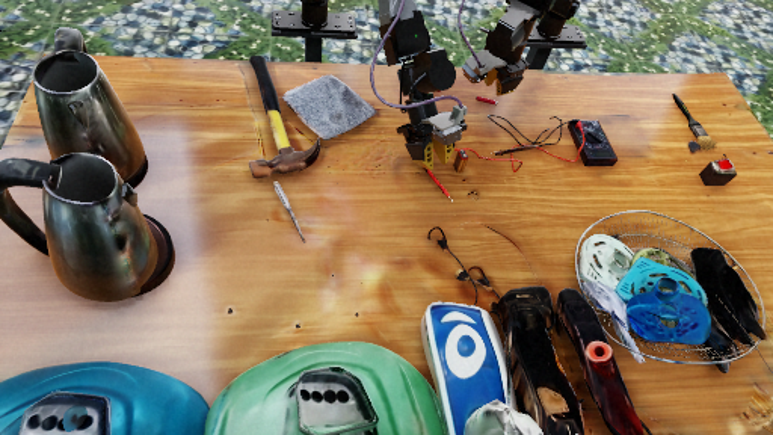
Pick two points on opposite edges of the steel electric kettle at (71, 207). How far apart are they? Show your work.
Real size ≈ 26.1 cm
Opposite edges: (25, 158), (150, 291)
Size in the image = √((150 - 25)² + (291 - 158)²) = 183 px
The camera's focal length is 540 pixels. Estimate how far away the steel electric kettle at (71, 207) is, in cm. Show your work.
Depth = focal length · real size / size in the image = 540 · 26.1 / 183 = 77.0 cm
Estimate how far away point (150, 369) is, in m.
0.774
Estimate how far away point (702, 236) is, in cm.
112.1
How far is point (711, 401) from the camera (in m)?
0.905
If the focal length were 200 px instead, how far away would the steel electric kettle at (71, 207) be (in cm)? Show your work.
Depth = focal length · real size / size in the image = 200 · 26.1 / 183 = 28.5 cm
